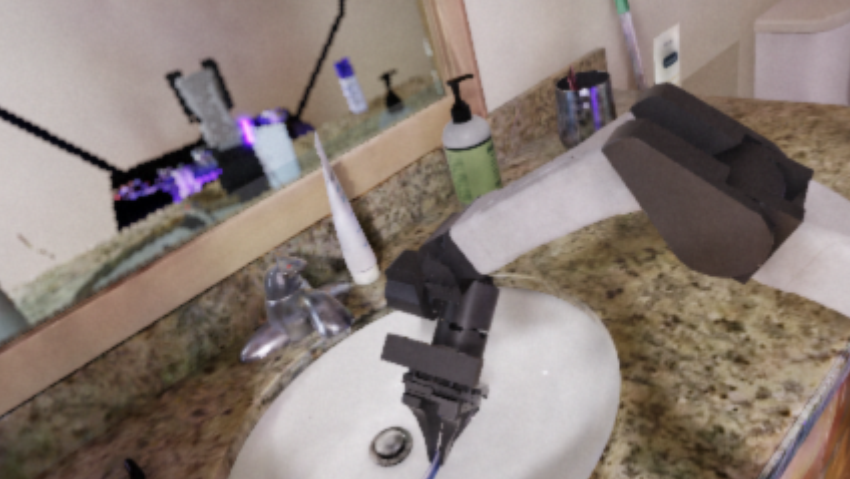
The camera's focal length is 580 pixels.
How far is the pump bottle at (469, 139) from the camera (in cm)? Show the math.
Actual size: about 6.5 cm
Edges: (443, 146), (490, 134)
Size in the image = sqrt((490 - 443)^2 + (146 - 134)^2) = 49 px
Distance = focal length * actual size / size in the image = 580 * 6.5 / 49 = 76.9 cm
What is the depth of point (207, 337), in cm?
69.4
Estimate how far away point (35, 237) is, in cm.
56.2
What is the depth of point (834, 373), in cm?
47.2
